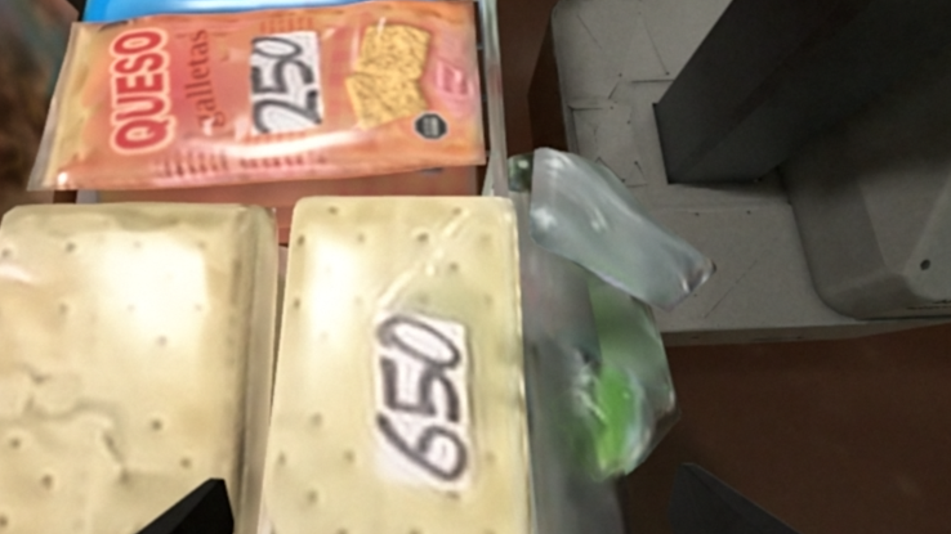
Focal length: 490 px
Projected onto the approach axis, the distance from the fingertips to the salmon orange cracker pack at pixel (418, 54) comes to 7 centimeters.
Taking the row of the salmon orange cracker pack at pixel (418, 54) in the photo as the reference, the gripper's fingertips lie below it.
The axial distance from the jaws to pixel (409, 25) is 8 centimeters.
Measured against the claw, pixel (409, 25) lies left.
